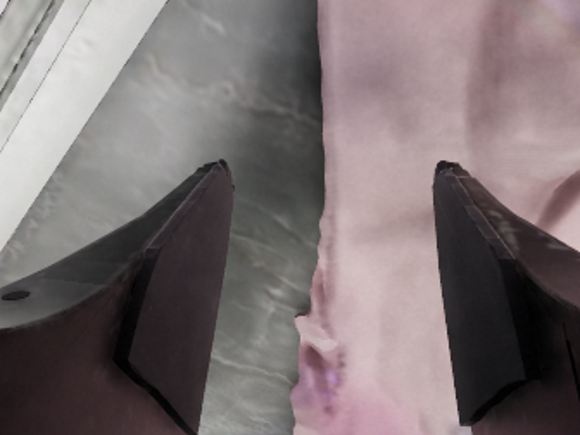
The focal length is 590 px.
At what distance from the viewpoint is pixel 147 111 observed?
0.17 metres

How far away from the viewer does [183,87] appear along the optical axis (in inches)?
6.53

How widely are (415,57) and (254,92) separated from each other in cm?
4.6

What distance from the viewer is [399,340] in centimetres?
19.8

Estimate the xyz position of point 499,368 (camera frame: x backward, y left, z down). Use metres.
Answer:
(-0.092, -0.033, 0.023)

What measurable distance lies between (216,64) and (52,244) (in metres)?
0.08

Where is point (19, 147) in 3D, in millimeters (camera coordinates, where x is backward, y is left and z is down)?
(-200, 88, -24)

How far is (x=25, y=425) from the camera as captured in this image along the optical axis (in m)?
0.07

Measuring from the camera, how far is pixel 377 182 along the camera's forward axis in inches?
6.67

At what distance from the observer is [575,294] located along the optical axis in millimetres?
74

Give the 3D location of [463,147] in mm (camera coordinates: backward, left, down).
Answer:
(-161, -49, -20)

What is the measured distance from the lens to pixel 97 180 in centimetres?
18.4

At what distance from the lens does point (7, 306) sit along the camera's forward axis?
0.245 ft

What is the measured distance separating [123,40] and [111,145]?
32mm

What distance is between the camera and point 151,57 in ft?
0.53
